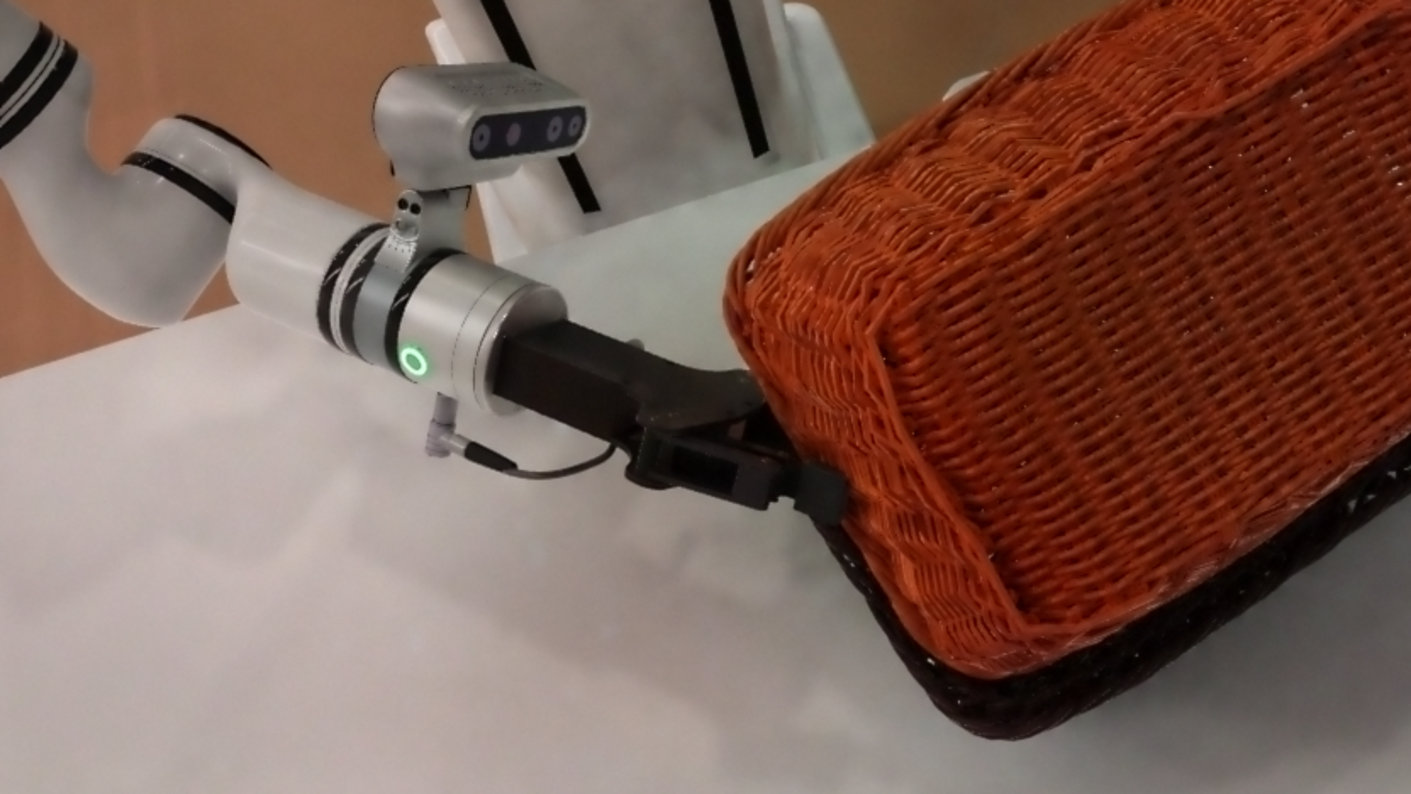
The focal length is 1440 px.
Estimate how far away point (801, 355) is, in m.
0.496
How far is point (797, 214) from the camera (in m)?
0.527
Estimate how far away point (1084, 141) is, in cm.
48.1
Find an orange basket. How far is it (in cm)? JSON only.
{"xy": [1189, 26], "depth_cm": 51.5}
